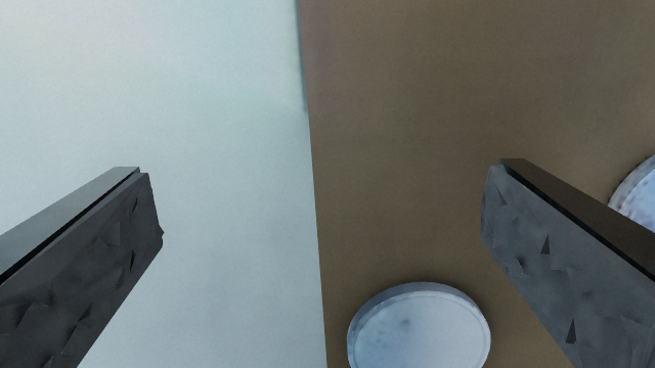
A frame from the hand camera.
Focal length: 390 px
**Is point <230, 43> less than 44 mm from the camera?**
No

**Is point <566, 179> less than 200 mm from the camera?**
Yes

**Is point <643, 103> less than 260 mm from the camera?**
Yes

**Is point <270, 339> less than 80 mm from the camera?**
No

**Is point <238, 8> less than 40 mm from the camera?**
No

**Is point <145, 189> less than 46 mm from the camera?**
No

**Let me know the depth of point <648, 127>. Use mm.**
Approximately 112 mm

